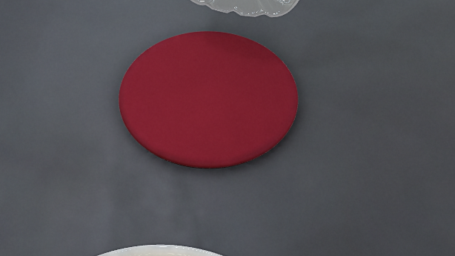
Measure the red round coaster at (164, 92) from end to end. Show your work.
True size ≈ 8.7 cm
Edges: (118, 99), (297, 99)
Apparent size = 297 - 118 = 179 px
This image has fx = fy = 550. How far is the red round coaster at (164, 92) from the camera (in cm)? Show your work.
Distance = focal length * true size / apparent size = 550 * 8.7 / 179 = 26.7 cm
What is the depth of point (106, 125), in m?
0.27
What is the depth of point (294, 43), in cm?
29.1
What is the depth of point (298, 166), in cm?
24.9
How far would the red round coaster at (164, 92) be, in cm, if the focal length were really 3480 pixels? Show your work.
Distance = focal length * true size / apparent size = 3480 * 8.7 / 179 = 169.1 cm
